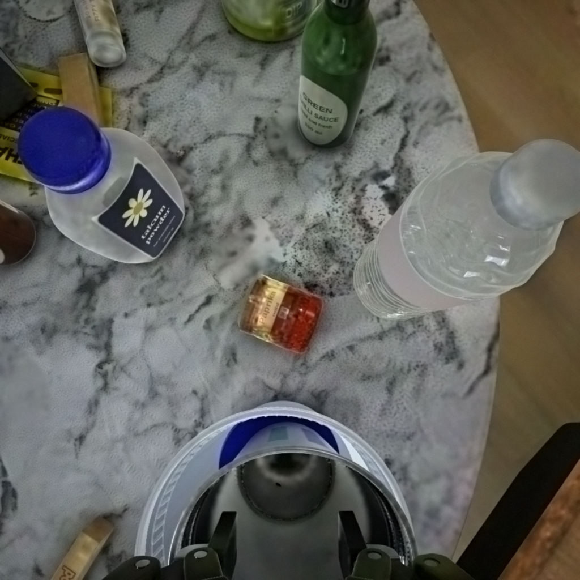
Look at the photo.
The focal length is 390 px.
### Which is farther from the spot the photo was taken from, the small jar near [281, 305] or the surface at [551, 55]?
the surface at [551, 55]

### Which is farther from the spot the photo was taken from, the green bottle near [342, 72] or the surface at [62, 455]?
the surface at [62, 455]

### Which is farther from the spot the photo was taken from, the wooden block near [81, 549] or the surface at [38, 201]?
the surface at [38, 201]

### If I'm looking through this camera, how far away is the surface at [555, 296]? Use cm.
106.9cm

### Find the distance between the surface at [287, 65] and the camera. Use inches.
13.5in

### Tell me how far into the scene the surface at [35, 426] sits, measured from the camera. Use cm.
29.8cm

